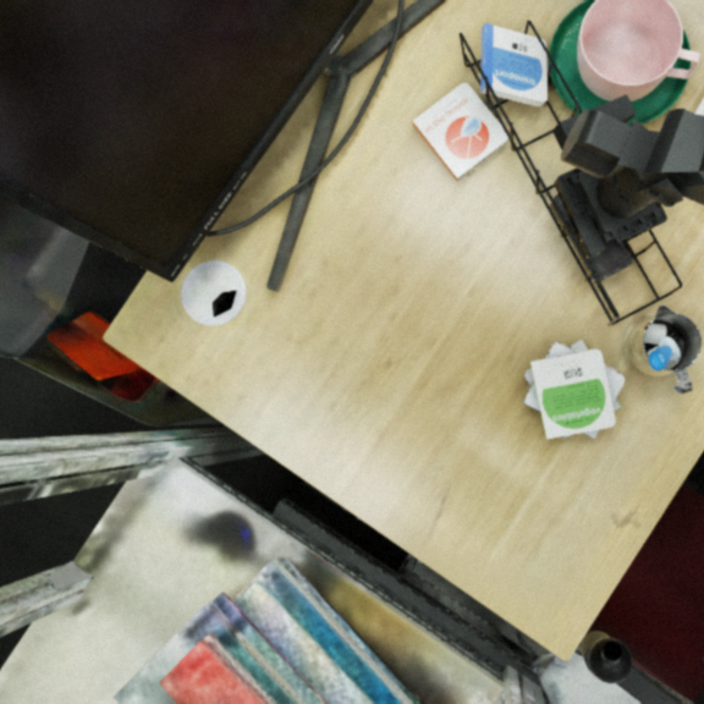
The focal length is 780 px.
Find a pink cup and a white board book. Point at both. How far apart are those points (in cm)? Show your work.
Pink cup: pixel (630, 38), depth ≈ 103.7 cm
White board book: pixel (467, 125), depth ≈ 103.6 cm
Difference across the image ≈ 24.6 cm
Depth difference = 103.7 - 103.6 = 0.1 cm
Straight-line distance = √(difference across the image² + depth difference²) = √(24.6² + 0.1²) = 24.6 cm
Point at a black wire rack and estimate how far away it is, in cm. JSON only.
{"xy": [539, 192], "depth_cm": 98.6}
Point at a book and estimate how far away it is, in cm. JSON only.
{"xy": [364, 666], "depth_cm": 100.0}
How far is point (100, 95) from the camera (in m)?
0.749
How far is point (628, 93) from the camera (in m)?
0.973
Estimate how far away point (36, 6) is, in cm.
64.8
